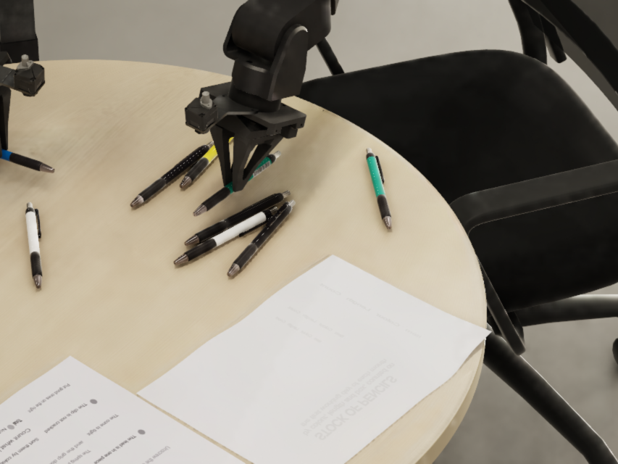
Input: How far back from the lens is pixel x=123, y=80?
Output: Close to 2.90 metres.
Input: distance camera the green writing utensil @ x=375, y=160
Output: It's 2.77 metres away.
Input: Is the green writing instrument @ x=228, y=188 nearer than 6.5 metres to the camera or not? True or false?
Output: true
